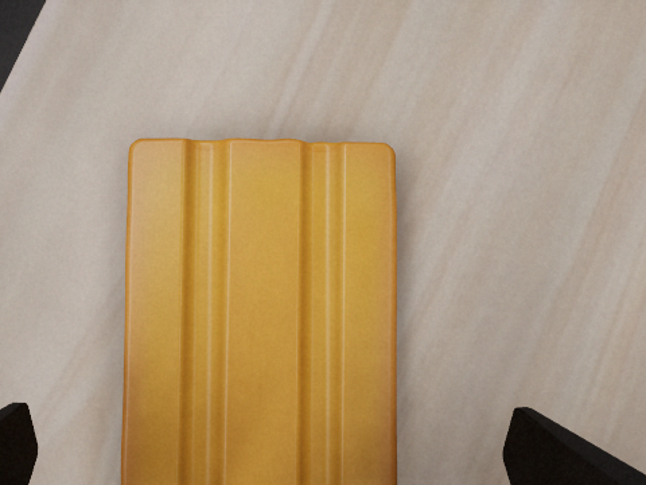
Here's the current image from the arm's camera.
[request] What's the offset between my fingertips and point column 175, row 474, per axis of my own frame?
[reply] 2.4 cm left / 2.7 cm down / 1.2 cm forward
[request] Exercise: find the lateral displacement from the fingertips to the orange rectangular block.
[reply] 0.9 cm right
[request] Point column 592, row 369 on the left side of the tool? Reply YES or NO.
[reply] NO
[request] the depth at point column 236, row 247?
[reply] 13.4 cm
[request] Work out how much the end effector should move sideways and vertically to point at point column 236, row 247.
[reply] 0.9 cm left / 2.3 cm up
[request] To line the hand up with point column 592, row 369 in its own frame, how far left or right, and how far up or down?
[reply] 10.1 cm right / 2.5 cm down
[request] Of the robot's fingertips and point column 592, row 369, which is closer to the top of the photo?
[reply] point column 592, row 369
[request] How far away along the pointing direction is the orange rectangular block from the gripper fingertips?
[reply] 3.1 cm
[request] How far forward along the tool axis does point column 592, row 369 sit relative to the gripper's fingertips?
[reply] 4.9 cm
